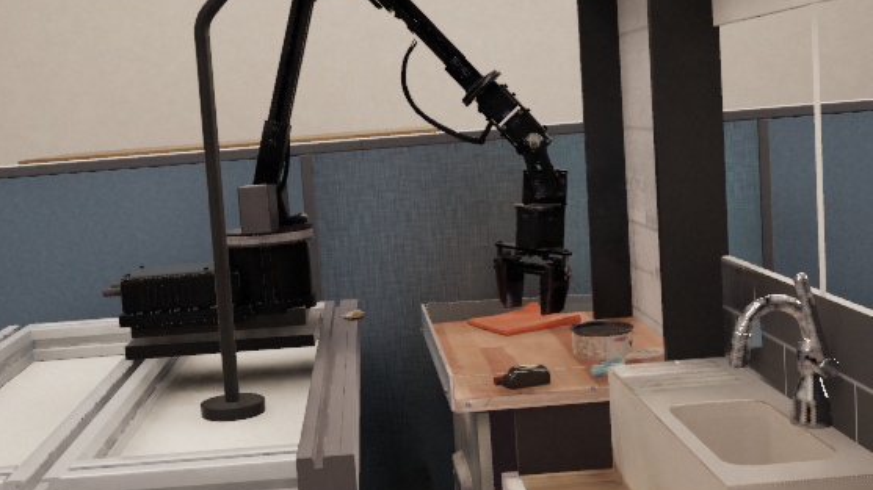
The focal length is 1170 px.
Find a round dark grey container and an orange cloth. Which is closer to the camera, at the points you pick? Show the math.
Round dark grey container: pixel (610, 335), depth ≈ 122.5 cm
Orange cloth: pixel (502, 324), depth ≈ 142.9 cm
Depths: 122.5 < 142.9
Closer: round dark grey container
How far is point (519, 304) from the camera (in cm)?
122.5
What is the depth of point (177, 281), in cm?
117.9
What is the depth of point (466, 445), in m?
1.286
